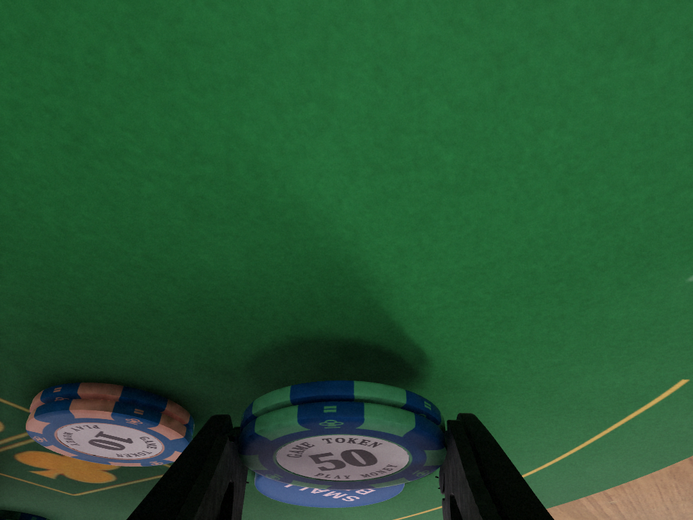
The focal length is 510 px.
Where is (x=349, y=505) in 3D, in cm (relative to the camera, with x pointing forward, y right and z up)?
(18.3, 0.1, -8.7)

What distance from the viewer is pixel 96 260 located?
0.280ft

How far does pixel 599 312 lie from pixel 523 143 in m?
0.046

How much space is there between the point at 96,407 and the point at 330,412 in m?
0.064

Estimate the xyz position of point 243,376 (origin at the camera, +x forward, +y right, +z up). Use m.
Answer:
(0.117, -0.023, -0.026)

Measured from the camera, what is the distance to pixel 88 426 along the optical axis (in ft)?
0.402

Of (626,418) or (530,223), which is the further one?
(626,418)

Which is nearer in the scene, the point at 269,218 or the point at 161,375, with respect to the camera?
the point at 269,218

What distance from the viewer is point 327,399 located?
86 mm

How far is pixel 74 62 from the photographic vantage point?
0.192ft

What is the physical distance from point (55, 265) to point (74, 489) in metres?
0.136

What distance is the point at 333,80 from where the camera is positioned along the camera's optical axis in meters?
0.060

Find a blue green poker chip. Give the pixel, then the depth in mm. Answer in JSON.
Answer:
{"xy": [408, 437], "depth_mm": 89}

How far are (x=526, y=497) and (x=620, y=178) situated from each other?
4.8cm

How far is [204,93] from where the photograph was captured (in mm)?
61

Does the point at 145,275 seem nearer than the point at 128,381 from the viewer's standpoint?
Yes

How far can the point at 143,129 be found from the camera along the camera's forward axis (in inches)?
2.57

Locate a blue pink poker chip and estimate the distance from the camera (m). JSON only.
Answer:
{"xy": [57, 424], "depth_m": 0.122}

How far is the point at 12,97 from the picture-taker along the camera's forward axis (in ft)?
0.203
